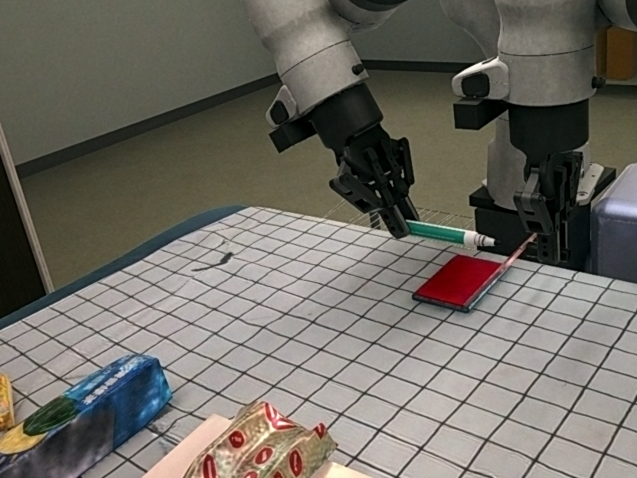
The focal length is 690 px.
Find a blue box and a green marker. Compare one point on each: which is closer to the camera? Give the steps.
Blue box: at (30, 444), depth ≈ 62.2 cm
Green marker: at (445, 232), depth ≈ 75.0 cm
Depths: 62.2 < 75.0
Closer to the camera: blue box
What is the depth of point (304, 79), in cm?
73.1
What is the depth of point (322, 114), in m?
0.742
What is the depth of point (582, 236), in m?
1.139
